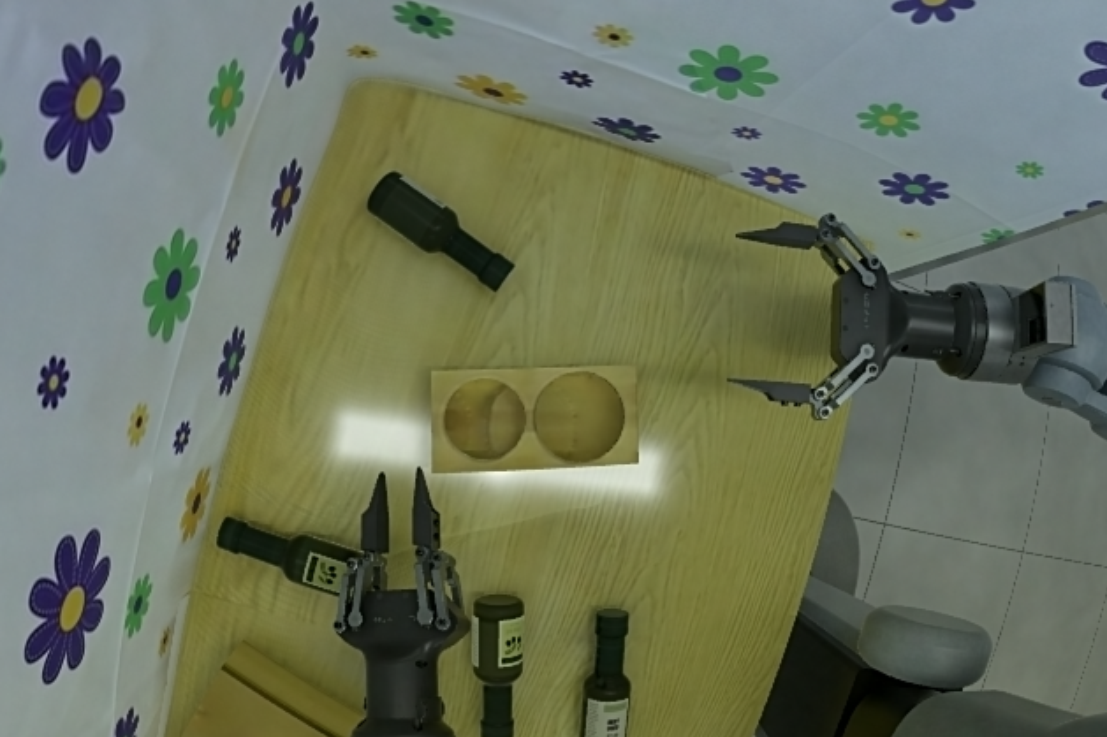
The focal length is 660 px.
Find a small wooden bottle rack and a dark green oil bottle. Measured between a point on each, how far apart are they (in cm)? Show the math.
Small wooden bottle rack: pixel (572, 417), depth ≈ 60.0 cm
Dark green oil bottle: pixel (412, 210), depth ≈ 57.2 cm
Offset in the image plane ≈ 23.7 cm
Depth offset = 60.0 - 57.2 = 2.8 cm
Straight-line distance = sqrt(offset in the image plane^2 + depth offset^2) = sqrt(23.7^2 + 2.8^2) = 23.9 cm
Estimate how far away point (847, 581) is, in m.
1.073
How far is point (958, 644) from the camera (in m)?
0.428
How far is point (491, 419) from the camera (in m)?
0.596
